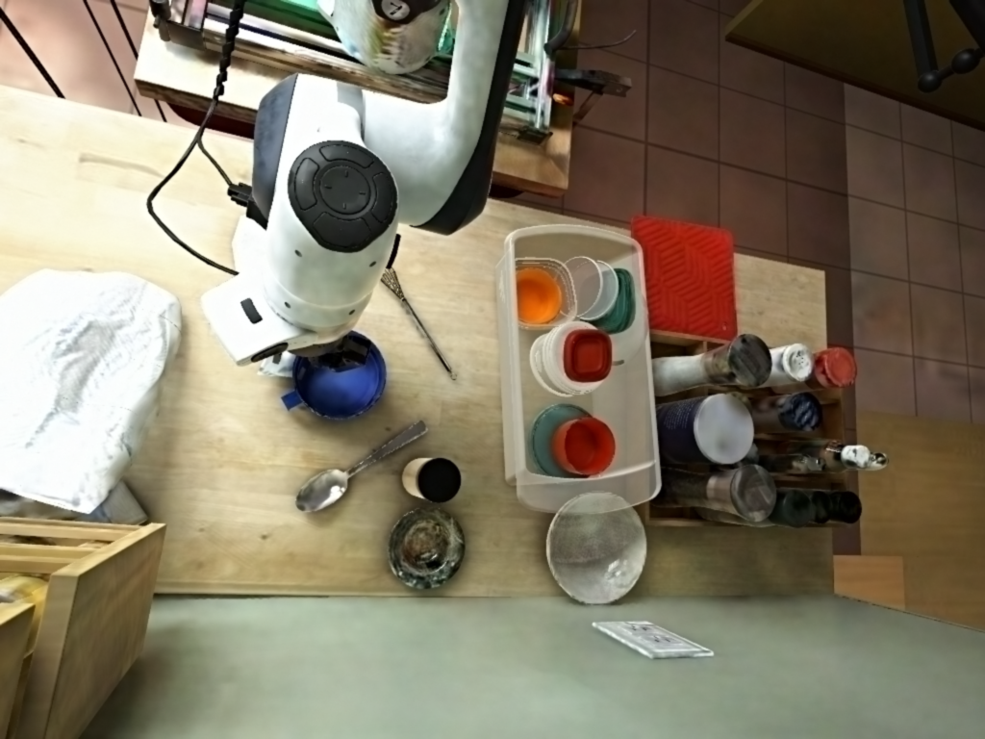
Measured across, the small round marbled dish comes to 3.8 inches.
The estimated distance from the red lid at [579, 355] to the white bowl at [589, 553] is 10.8 inches.
